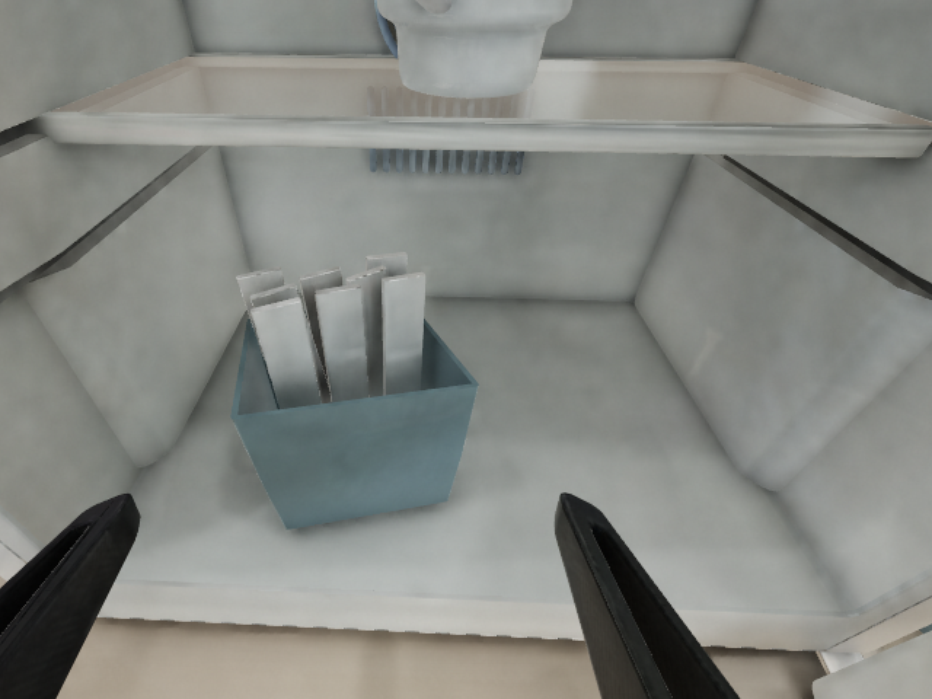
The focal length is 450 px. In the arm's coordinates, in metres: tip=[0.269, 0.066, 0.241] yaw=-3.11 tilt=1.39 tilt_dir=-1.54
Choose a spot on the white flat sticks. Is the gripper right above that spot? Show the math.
White flat sticks: at (331, 361)
Going straight down, the gripper lands at: (369, 677)
Error right in the picture ≈ -0.015 m
Error up in the picture ≈ 0.077 m
Picture right, in the arm's axes = (cos(yaw), sin(yaw)) = (cos(-3.11), sin(-3.11)) = (-1.000, -0.032)
Picture up, in the arm's axes = (-sin(yaw), cos(yaw)) = (0.032, -1.000)
Move = error right * picture right + error up * picture up = -0.015 * (-1.000, -0.032) + 0.077 * (0.032, -1.000) = (0.017, -0.077) m
New position = tip + move = (0.269, 0.066) + (0.017, -0.077) = (0.286, -0.011) m
Length of the move = sqrt(0.017^2 + (-0.077)^2) = 0.079 m
Lined up (within 0.02 m)? 0.079 >= 0.02, so no
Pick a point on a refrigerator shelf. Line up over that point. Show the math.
Refrigerator shelf: at (259, 92)
Going straight down, the gripper lands at: (369, 677)
Error right in the picture ≈ -0.042 m
Error up in the picture ≈ 0.142 m
Picture right, in the arm's axes = (cos(yaw), sin(yaw)) = (cos(-3.11), sin(-3.11)) = (-1.000, -0.032)
Picture up, in the arm's axes = (-sin(yaw), cos(yaw)) = (0.032, -1.000)
Move = error right * picture right + error up * picture up = -0.042 * (-1.000, -0.032) + 0.142 * (0.032, -1.000) = (0.047, -0.141) m
New position = tip + move = (0.269, 0.066) + (0.047, -0.141) = (0.316, -0.075) m
Length of the move = sqrt(0.047^2 + (-0.141)^2) = 0.149 m
Lined up before the move (within 0.02 m)? 0.149 >= 0.02, so no
